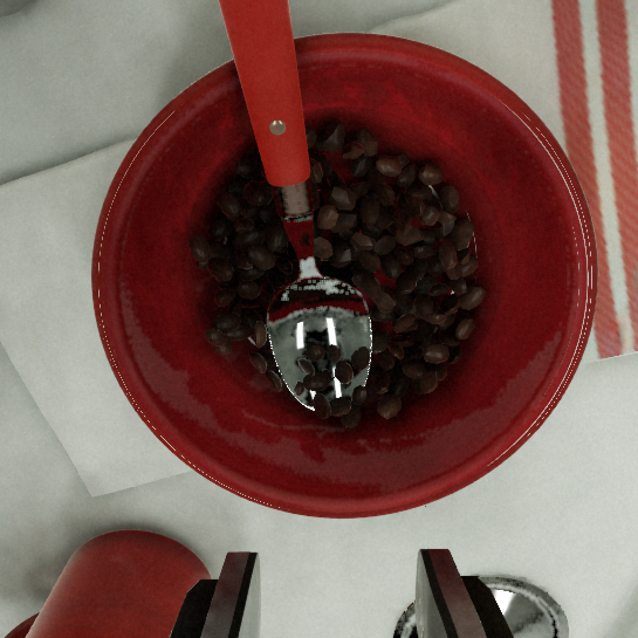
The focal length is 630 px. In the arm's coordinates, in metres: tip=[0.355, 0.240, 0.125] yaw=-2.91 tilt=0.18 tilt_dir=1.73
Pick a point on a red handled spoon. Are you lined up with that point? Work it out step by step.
Red handled spoon: at (256, 40)
Going straight down, the gripper lands at: (335, 357)
Offset right in the image: about -0.020 m
Offset up in the image: about 0.111 m
Image right, in the arm's axes = (cos(yaw), sin(yaw)) = (cos(-2.91), sin(-2.91)) = (-0.973, -0.230)
Image up, in the arm's axes = (-sin(yaw), cos(yaw)) = (0.230, -0.973)
Move = offset right * image right + offset up * image up = -0.020 * (-0.973, -0.230) + 0.111 * (0.230, -0.973) = (0.045, -0.103) m
Target = tip + move = (0.355, 0.240) + (0.045, -0.103) = (0.400, 0.137) m
Length of the move = sqrt(0.045^2 + (-0.103)^2) = 0.112 m
Lined up (within 0.02 m)? 0.112 >= 0.02, so no
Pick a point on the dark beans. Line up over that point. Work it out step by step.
Dark beans: at (258, 242)
Going straight down, the gripper lands at: (335, 357)
Offset right in the image: about -0.029 m
Offset up in the image: about 0.046 m
Image right, in the arm's axes = (cos(yaw), sin(yaw)) = (cos(-2.91), sin(-2.91)) = (-0.973, -0.230)
Image up, in the arm's axes = (-sin(yaw), cos(yaw)) = (0.230, -0.973)
Move = offset right * image right + offset up * image up = -0.029 * (-0.973, -0.230) + 0.046 * (0.230, -0.973) = (0.039, -0.038) m
Target = tip + move = (0.355, 0.240) + (0.039, -0.038) = (0.394, 0.202) m
Length of the move = sqrt(0.039^2 + (-0.038)^2) = 0.054 m
Lined up already (within 0.02 m)? 0.054 >= 0.02, so no
